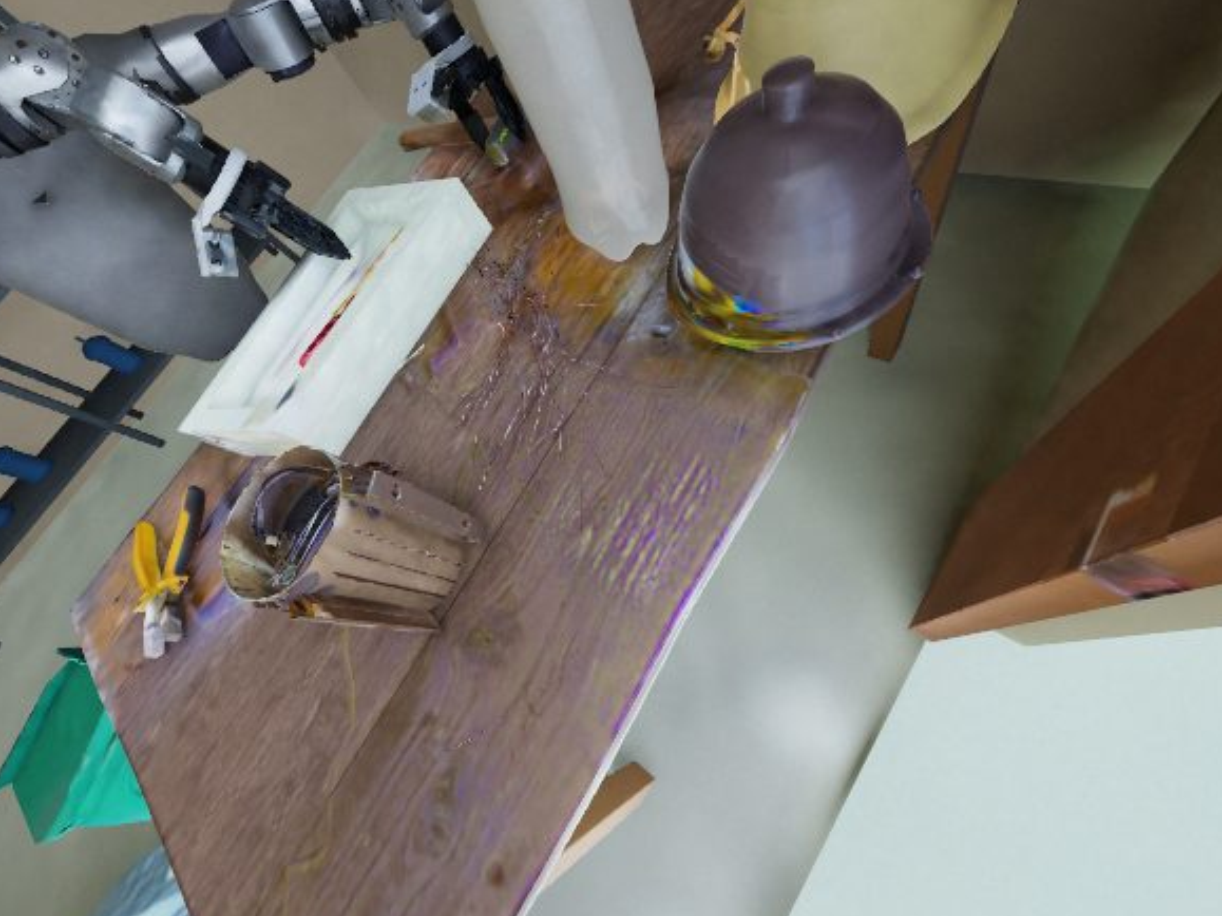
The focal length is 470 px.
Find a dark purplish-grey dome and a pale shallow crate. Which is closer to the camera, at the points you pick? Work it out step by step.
Dark purplish-grey dome: pixel (819, 250), depth ~ 29.9 cm
Pale shallow crate: pixel (359, 355), depth ~ 52.3 cm
Compare the depths: 29.9 < 52.3
Closer: dark purplish-grey dome
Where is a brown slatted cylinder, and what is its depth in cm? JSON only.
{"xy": [383, 575], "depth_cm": 35.2}
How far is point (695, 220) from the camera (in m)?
0.33
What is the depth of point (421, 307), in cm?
56.3
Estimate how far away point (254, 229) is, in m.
0.45
